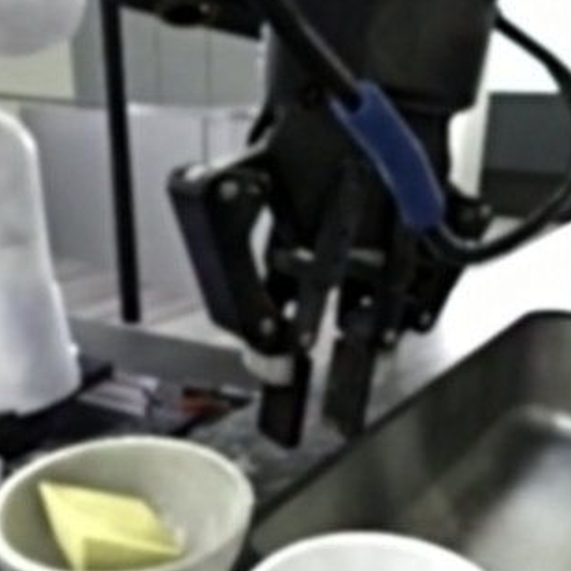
### Need depth of pixel column 397, row 358 from the camera. Give it in inches. Return JSON.
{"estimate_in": 24.5}

### Which of these two is further from the camera: pixel column 293, row 329, pixel column 456, row 317? Return JSON.
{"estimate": "pixel column 456, row 317"}

### Tell me how far into the scene pixel column 334, row 104 sits, measured from the camera. Give it in inches. Return JSON.
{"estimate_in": 6.0}

### I want to know how far pixel column 456, row 317 is from pixel column 293, row 329. Give it in inches. Return JSON.
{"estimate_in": 20.3}

### How far does pixel column 203, row 21 lie from the point of view of this shot in inches? Return JSON.
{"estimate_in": 11.8}

### Taking depth into account, what's the distance between pixel column 10, row 507 and pixel column 397, row 358 in inches? Return JSON.
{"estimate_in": 15.2}

### How far back from the lens is pixel column 232, row 471 in inches? Return JSON.
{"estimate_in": 13.0}

